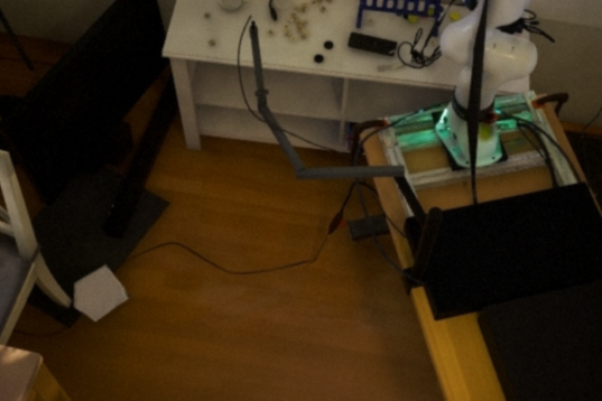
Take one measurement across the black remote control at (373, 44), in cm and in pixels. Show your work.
Physical span ≈ 16.1 cm
Endpoints: (348, 39), (395, 49)
Apparent span = √((395 − 348)² + (49 − 39)²) = 48 px
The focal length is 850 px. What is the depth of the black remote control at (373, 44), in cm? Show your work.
Depth = focal length × physical span / apparent span = 850 × 16.1 / 48 = 285.1 cm
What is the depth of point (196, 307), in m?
3.01
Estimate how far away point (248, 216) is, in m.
3.21
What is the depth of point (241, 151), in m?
3.35
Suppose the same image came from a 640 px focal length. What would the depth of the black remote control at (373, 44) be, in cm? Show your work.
Depth = focal length × physical span / apparent span = 640 × 16.1 / 48 = 214.7 cm
